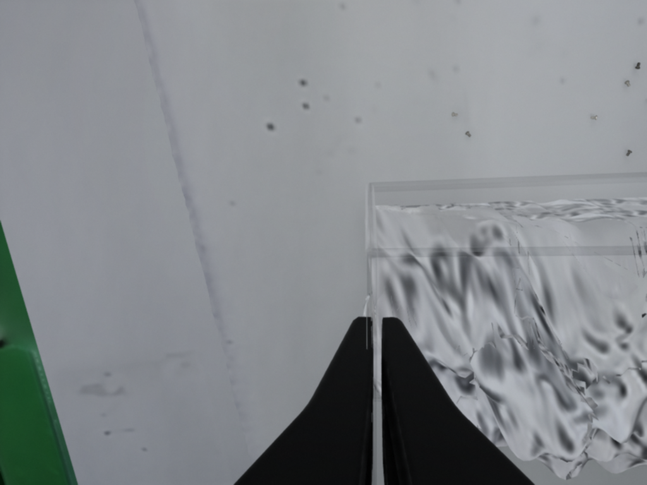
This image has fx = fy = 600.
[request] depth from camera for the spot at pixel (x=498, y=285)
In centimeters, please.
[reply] That's 12.1 cm.
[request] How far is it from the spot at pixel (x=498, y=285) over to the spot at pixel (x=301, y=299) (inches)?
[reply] Close to 3.2 in.
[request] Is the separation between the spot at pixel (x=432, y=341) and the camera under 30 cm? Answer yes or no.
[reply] Yes
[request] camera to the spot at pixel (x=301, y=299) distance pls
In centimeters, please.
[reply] Its depth is about 19.0 cm.
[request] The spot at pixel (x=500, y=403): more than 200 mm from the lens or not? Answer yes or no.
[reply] No
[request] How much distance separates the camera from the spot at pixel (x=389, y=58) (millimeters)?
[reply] About 169 mm.
